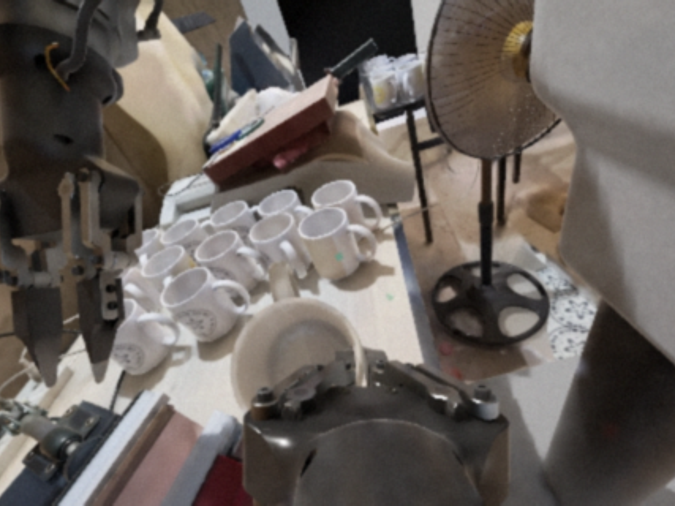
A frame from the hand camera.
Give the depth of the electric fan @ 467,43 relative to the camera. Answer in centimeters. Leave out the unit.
53.4
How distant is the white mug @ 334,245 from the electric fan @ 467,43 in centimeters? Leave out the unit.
41.0
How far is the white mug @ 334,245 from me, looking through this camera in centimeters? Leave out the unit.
49.9
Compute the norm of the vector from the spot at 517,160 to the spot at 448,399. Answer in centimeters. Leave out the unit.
186.9
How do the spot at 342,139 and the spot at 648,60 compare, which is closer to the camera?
spot at 648,60
